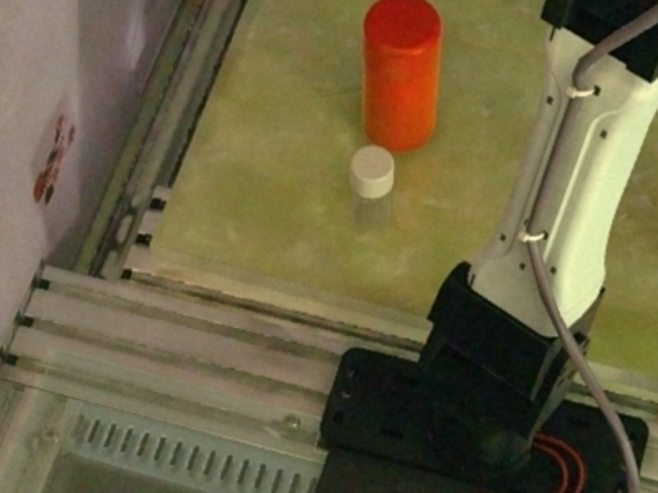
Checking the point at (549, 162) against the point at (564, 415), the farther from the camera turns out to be the point at (564, 415).
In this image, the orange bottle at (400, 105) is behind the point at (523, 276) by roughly 22 cm.
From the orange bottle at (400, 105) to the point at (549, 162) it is 30 cm.
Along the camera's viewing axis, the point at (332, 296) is 125 cm out.
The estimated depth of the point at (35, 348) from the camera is 123 cm.
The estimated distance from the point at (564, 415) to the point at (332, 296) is 18 cm.
